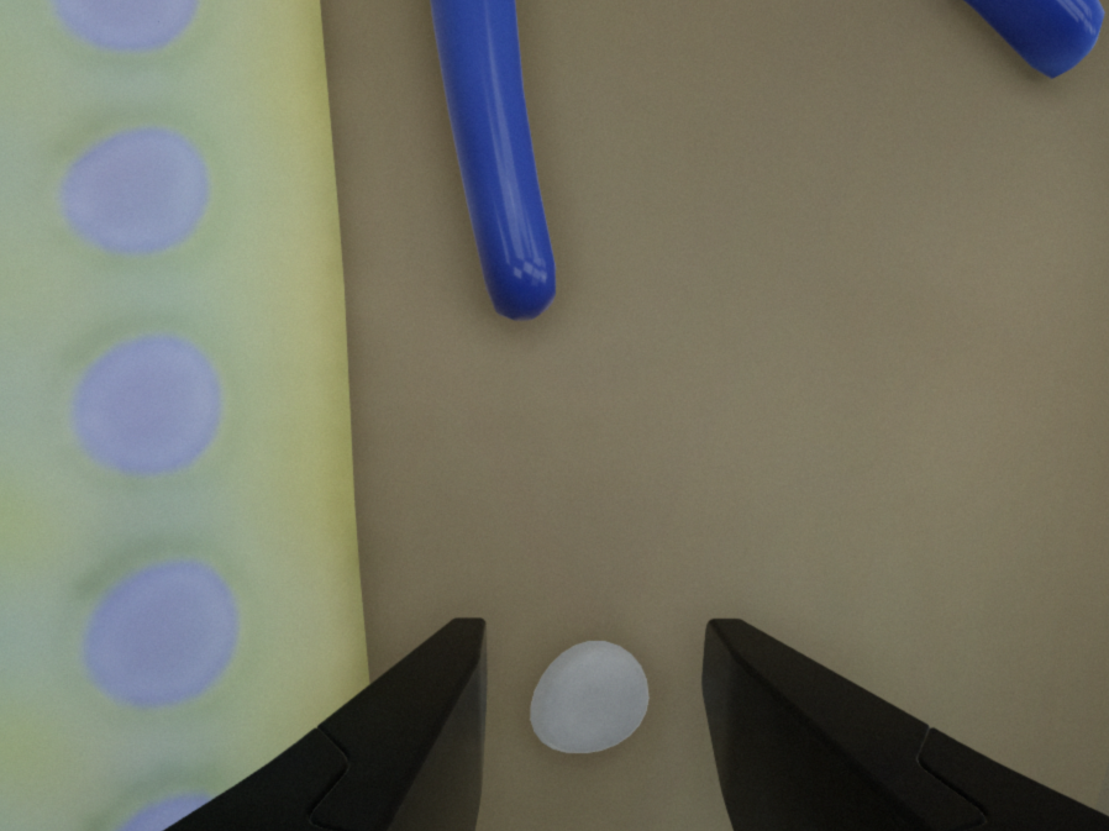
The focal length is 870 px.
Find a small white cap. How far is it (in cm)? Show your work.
Pixel: (595, 713)
Edges: (532, 697), (648, 697)
Span in pixels = 648 - 532 = 116 px
Real span ~ 1.5 cm
Distance = focal length * real span / span in pixels = 870 * 1.5 / 116 = 11.2 cm
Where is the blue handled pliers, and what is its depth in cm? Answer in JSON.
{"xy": [462, 27], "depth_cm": 11.6}
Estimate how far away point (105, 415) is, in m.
0.114
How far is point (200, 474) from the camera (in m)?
0.115
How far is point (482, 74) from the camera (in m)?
0.115
